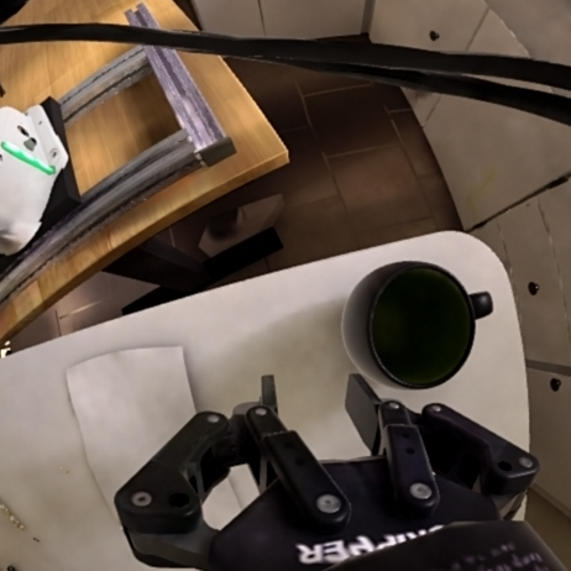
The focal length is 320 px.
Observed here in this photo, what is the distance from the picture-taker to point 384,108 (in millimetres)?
1141

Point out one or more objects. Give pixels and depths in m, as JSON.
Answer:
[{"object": "black mug", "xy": [402, 303], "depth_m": 0.306}]

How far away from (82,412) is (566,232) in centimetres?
96.2

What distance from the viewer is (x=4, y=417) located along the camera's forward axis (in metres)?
0.322

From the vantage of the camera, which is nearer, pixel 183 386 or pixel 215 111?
pixel 183 386

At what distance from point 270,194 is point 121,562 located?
1123 millimetres

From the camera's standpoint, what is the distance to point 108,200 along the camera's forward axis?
30.3cm

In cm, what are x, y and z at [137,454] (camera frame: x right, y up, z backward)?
(-17.0, -19.4, -30.1)

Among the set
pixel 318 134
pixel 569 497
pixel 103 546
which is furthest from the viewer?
pixel 318 134

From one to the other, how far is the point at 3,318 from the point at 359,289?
0.487 m

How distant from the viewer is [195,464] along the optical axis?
8.7 cm

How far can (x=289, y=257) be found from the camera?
42.85 inches

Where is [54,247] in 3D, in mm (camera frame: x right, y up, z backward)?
(-273, 53, -307)

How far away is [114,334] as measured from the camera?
12.85 inches

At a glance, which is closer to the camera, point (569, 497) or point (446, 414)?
point (446, 414)

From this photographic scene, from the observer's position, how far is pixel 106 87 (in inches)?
13.45

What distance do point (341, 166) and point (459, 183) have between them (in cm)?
43.0

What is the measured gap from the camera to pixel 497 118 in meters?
0.633
